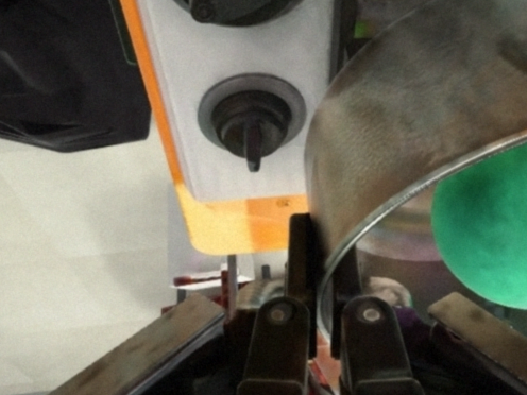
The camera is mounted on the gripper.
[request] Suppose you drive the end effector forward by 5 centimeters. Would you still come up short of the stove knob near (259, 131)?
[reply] Yes
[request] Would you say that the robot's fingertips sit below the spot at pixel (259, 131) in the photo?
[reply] Yes
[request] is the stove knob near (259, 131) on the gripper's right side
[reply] No
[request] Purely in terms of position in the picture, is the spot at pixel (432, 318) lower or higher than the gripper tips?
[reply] Lower
